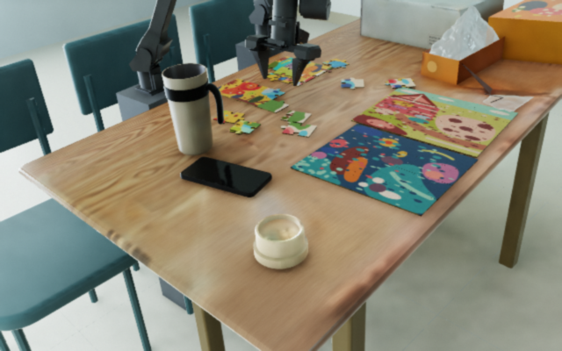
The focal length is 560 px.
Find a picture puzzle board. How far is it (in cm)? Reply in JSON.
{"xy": [368, 154], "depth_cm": 112.6}
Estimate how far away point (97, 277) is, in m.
1.328
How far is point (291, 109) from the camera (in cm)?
133.8
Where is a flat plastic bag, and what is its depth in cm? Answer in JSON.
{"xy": [496, 101], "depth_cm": 129.5}
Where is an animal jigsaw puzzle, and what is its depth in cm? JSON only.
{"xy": [242, 90], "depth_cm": 144.4}
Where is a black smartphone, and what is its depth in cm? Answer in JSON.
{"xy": [212, 171], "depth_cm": 108.8}
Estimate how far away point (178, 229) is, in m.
0.952
